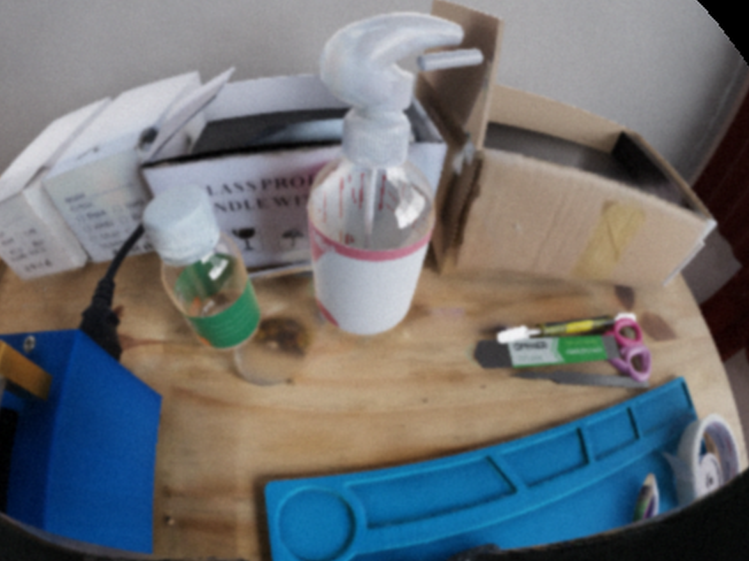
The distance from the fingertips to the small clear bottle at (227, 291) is 131 mm.
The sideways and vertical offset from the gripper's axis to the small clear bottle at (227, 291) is 62 mm left and 69 mm up.
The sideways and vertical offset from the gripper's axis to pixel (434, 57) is 26 mm right and 149 mm up.
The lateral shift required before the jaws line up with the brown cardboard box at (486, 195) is 79 mm right.
